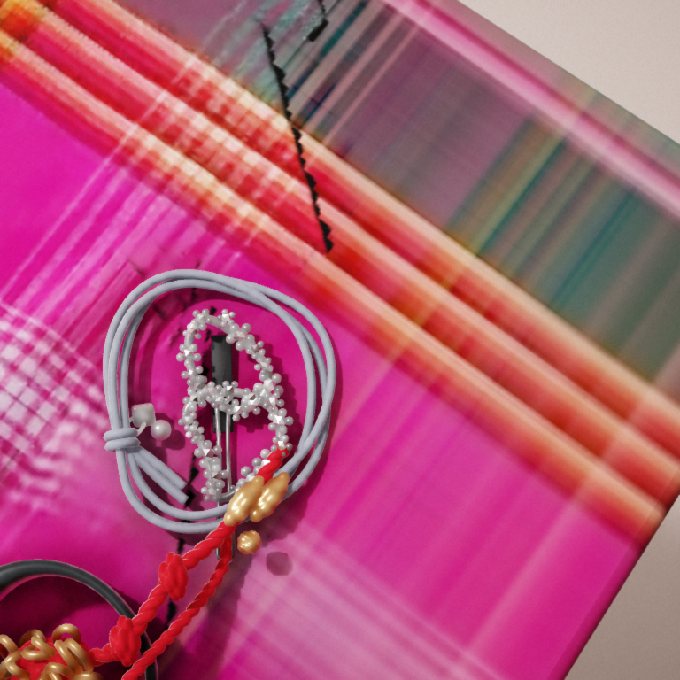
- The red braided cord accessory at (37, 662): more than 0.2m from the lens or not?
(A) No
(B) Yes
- (B) Yes
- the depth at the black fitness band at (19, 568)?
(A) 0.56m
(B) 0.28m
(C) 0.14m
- (B) 0.28m
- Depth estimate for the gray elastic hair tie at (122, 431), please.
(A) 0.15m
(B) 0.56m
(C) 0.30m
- (C) 0.30m
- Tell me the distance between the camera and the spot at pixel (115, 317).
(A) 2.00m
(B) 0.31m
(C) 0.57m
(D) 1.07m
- (B) 0.31m
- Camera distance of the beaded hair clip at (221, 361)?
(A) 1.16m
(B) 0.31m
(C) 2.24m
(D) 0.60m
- (B) 0.31m
